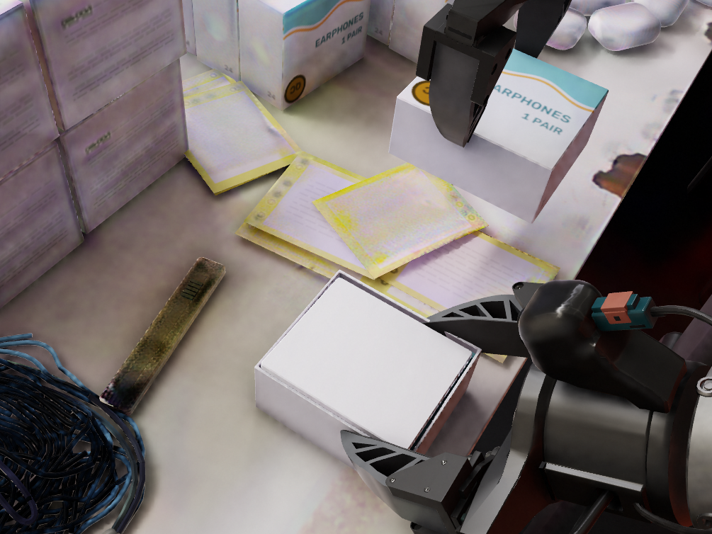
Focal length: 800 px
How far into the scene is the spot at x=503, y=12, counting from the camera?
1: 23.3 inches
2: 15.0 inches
2
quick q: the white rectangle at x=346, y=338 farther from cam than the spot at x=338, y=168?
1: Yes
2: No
2
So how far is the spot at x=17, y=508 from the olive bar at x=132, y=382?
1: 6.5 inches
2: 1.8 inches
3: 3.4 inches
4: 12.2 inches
3
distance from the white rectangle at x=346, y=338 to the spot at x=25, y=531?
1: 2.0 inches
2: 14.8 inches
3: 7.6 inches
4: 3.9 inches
3
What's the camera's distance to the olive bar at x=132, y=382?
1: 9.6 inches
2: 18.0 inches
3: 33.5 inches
2
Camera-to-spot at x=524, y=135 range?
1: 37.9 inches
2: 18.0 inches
2
